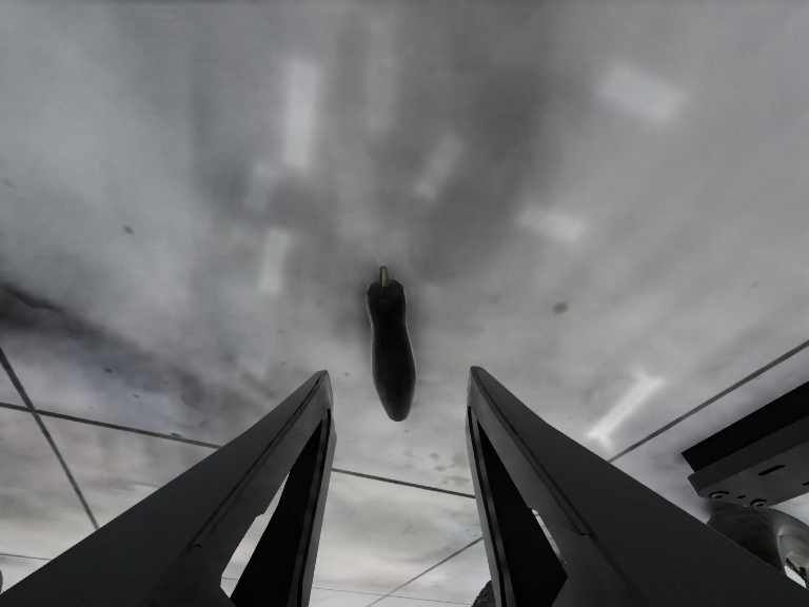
Given the black handled screwdriver and the surface at (281, 319), the closer one to the gripper is the black handled screwdriver.
In the plane perpendicular to the gripper's axis, the tool must move to align with the surface at (801, 56) by 0.121 m to the right and 0.091 m up.
For pointing at the surface at (18, 45), the required shift in the wrist image is up.
Projected onto the approach axis, the distance from the fingertips to the surface at (18, 45) comes to 0.048 m.
Lining my fingers up with the surface at (18, 45) takes a sideways move of 0.112 m to the left.
The forward distance from the fingertips along the gripper's axis to the surface at (801, 56) is 0.040 m.
